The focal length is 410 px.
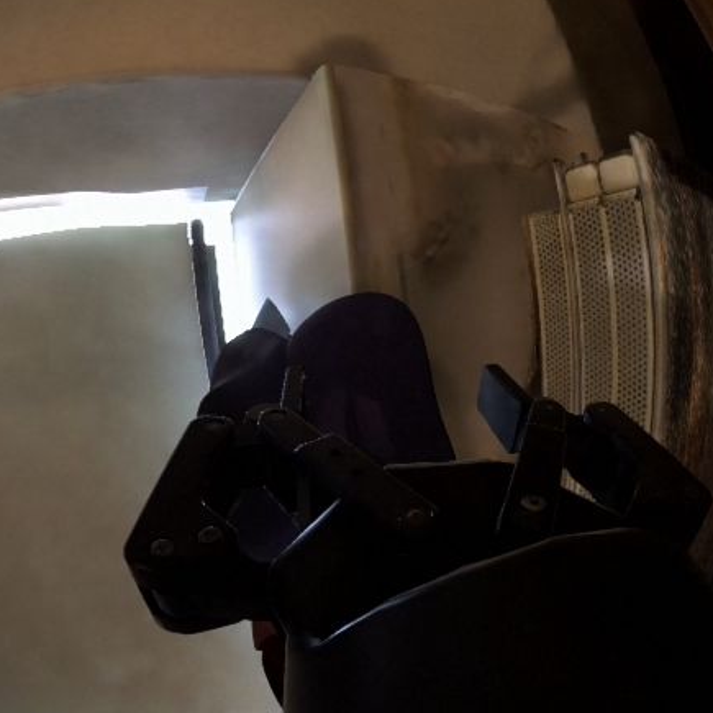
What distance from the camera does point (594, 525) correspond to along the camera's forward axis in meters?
0.076

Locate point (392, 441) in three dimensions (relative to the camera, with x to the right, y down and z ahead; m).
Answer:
(0.019, 0.045, 0.209)

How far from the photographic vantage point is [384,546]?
0.075m

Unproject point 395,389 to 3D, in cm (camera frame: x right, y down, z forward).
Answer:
(1.9, 1.6, 19.6)

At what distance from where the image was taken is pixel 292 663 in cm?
5.0

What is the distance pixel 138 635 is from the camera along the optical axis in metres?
0.540

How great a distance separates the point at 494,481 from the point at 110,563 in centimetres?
66.6

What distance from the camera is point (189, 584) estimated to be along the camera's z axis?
0.221 ft

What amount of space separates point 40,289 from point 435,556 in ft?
1.869

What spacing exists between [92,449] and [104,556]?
0.188 meters

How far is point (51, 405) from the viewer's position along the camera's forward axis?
17.60 inches

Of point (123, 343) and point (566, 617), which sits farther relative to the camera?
point (123, 343)

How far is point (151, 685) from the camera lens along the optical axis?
1.847 feet

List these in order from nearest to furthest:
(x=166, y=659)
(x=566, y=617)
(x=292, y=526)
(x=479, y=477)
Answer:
(x=566, y=617) < (x=479, y=477) < (x=292, y=526) < (x=166, y=659)

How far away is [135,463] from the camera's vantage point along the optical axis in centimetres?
52.4

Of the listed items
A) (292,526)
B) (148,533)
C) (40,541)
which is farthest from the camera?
(40,541)

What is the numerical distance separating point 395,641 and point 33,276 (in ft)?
1.922

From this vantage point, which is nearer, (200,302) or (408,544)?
(408,544)

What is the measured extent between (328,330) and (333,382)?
0.102ft

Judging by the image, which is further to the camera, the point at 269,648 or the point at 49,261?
the point at 269,648

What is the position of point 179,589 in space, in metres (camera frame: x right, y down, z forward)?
(-0.034, 0.047, 0.067)

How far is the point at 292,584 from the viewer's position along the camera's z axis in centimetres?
6.5

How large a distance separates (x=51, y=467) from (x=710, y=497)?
663mm
